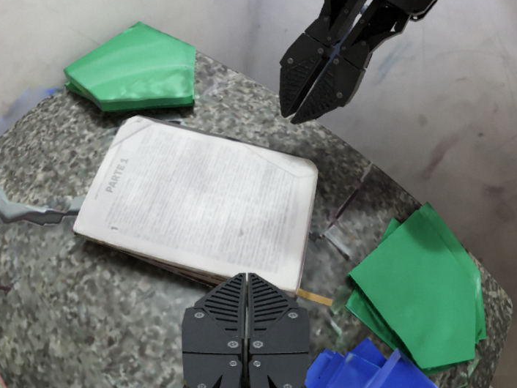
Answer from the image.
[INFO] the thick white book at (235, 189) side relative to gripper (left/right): Left.
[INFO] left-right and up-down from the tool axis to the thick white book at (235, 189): Left: 11 mm, up: 51 mm.
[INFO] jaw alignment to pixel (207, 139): Left: 40 mm, up: 97 mm.
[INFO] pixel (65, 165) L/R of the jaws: Left.
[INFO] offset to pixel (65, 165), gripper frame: Left: 212 mm, up: 81 mm, forward: 133 mm.
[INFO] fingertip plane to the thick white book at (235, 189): 98 mm.
